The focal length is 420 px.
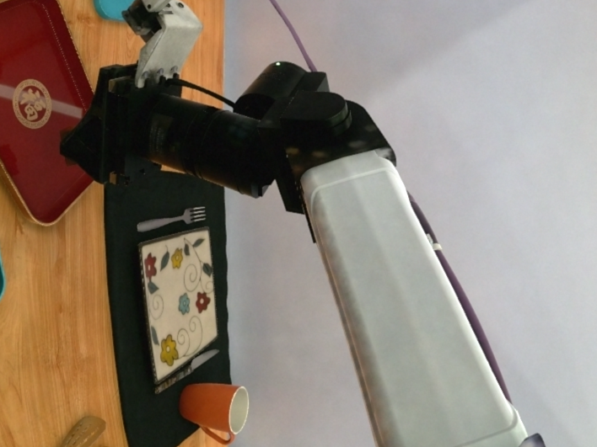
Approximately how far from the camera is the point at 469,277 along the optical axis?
2.470ft

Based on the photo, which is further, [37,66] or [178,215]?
[178,215]

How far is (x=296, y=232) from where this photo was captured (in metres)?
0.845

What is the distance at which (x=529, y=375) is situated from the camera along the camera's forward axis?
71.0cm

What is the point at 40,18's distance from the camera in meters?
0.369

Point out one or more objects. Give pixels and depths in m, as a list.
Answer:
- orange mug (233, 402): 0.684 m
- rectangular floral plate (180, 258): 0.655 m
- silver knife (164, 383): 0.591 m

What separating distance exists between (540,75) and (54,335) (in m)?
0.936

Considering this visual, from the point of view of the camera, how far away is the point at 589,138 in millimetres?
691

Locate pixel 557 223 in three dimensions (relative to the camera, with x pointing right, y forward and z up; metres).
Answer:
(0.506, 0.708, 0.010)

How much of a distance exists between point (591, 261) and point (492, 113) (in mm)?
349

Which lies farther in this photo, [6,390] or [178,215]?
[178,215]

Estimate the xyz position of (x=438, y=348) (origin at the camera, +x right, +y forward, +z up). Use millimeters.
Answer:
(57, 156, -49)

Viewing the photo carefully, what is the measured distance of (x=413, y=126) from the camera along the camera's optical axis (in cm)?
78.8

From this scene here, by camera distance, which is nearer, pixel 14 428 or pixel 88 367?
pixel 14 428

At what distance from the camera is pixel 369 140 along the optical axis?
23.5cm

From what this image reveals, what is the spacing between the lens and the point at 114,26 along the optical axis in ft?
1.649

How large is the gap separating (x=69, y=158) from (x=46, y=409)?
11.04 inches

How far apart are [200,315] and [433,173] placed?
0.511 meters
